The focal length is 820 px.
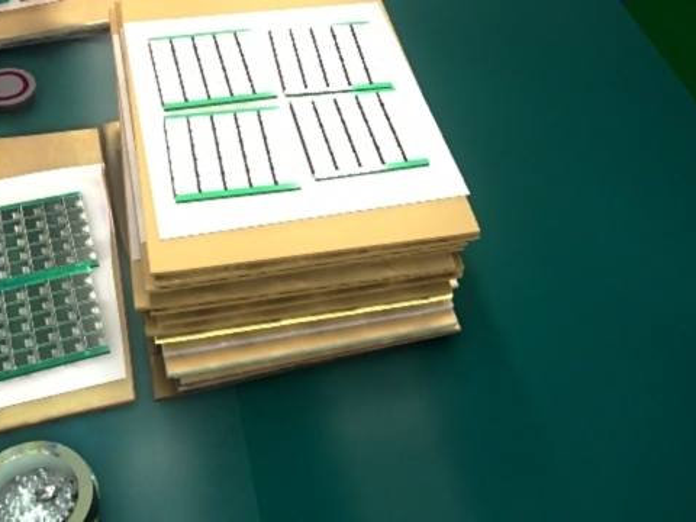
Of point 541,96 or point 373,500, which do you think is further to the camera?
point 541,96

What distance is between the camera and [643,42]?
1.14 meters

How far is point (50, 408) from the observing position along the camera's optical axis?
2.354 feet

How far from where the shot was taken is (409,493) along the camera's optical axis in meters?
0.70

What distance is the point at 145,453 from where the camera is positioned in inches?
27.73

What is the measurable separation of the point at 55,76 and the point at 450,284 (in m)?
0.57

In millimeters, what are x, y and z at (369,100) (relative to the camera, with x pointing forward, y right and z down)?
(757, 20, -149)

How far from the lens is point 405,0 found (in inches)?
45.55

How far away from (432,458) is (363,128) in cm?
30.2

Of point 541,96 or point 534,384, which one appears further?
point 541,96

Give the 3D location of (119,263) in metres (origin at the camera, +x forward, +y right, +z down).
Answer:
(0.828, -0.231, 0.002)

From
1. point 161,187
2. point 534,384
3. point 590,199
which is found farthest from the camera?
point 590,199

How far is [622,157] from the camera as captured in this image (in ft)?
3.25

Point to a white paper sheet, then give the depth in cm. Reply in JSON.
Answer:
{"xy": [94, 209], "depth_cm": 86.0}

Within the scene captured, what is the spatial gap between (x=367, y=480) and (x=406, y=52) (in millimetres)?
603

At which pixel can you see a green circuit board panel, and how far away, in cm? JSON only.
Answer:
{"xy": [19, 271], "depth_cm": 79.5}

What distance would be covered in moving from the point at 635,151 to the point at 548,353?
1.108 ft

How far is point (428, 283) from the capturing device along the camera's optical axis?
2.381 feet

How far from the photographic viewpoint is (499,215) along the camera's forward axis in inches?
35.97
